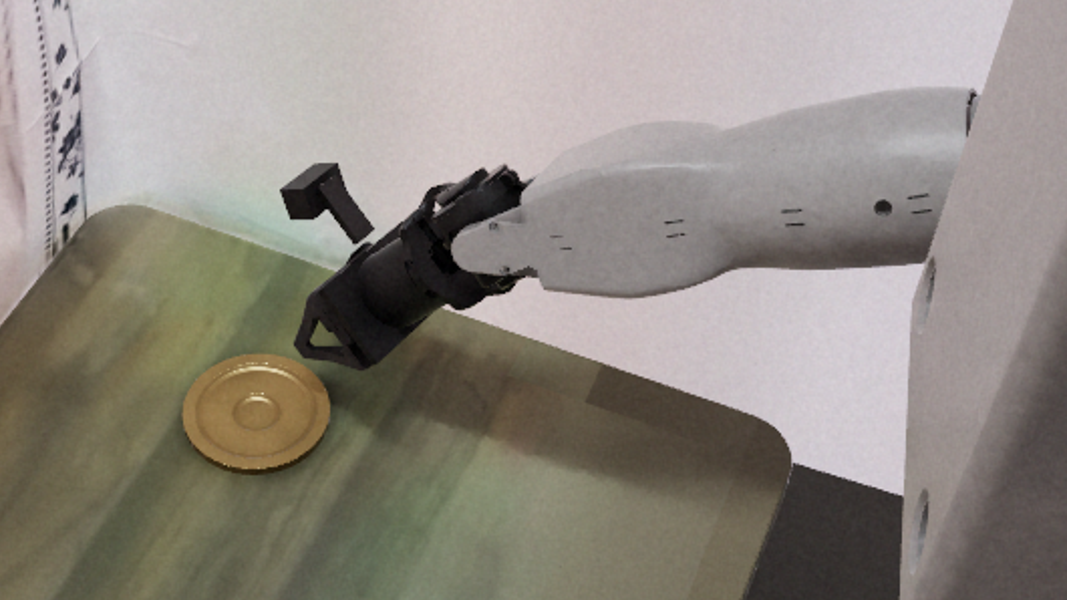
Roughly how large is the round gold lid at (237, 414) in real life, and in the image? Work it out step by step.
Actual size ~ 11.0 cm
Edges: (183, 414), (330, 414)
Apparent size = 330 - 183 = 147 px
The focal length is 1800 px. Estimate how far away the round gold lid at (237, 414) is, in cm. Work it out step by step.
Depth = focal length * actual size / apparent size = 1800 * 11.0 / 147 = 134.7 cm
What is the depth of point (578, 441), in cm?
135.9
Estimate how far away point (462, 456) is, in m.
1.346
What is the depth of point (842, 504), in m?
2.243
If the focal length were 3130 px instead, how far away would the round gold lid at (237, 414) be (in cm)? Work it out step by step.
Depth = focal length * actual size / apparent size = 3130 * 11.0 / 147 = 234.2 cm
